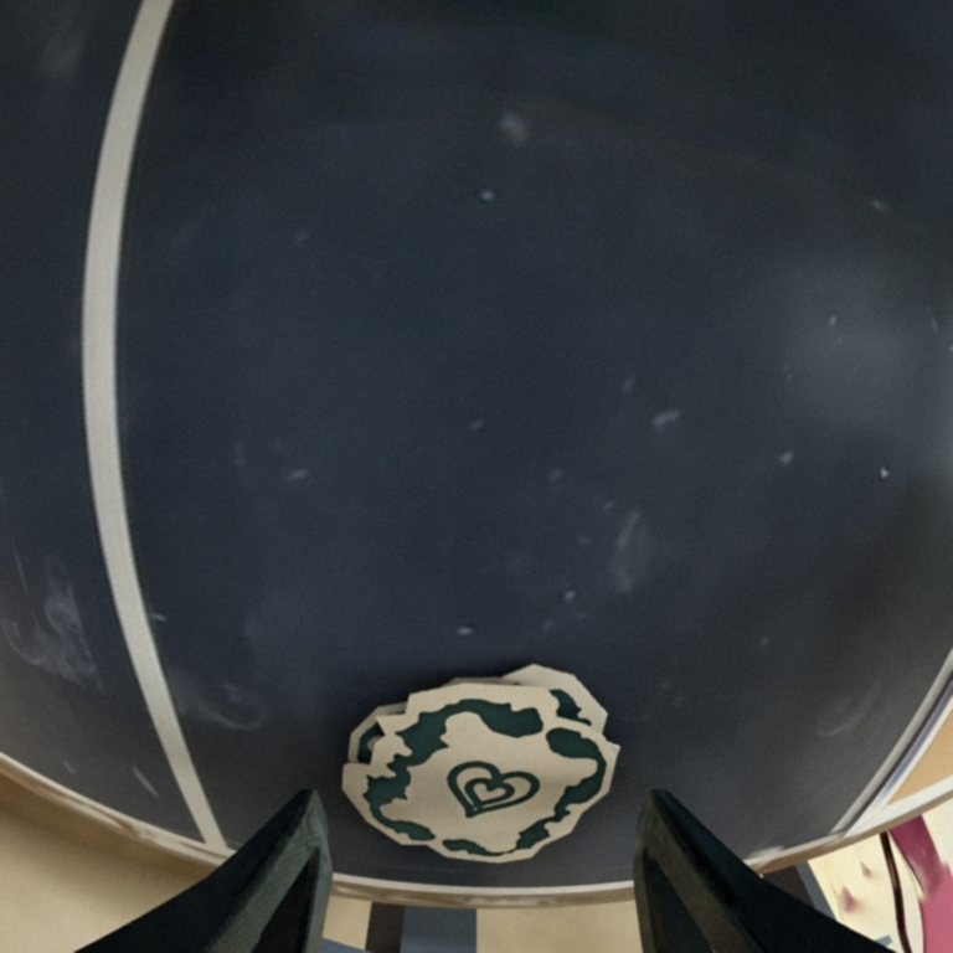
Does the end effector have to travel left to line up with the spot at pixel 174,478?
Yes.
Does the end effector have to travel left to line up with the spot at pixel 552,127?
No.
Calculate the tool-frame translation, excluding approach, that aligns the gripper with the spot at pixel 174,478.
Left: 54 mm; up: 70 mm.
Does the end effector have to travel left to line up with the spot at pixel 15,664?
Yes.
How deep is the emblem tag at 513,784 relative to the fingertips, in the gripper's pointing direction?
8 mm.
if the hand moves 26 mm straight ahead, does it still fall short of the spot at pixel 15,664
No.
